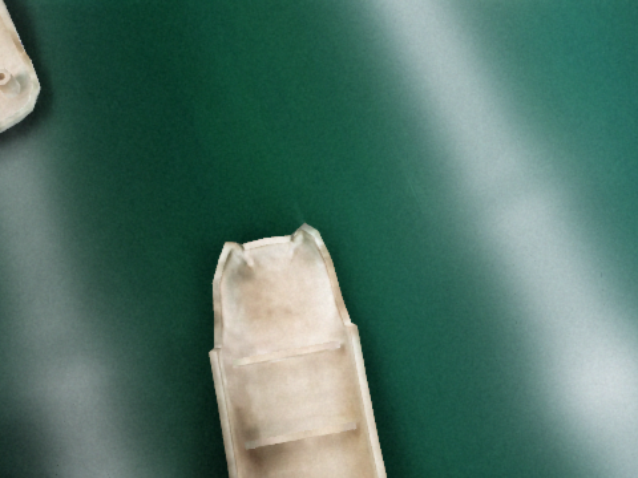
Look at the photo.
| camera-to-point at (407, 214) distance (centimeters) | 15.8 |
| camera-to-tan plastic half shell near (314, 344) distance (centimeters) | 14.6 |
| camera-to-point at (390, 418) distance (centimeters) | 14.4 |
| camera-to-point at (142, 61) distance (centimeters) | 17.0 |
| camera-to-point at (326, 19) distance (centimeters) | 17.4 |
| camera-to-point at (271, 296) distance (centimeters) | 15.0 |
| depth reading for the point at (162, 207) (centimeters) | 15.8 |
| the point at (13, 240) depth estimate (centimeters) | 15.5 |
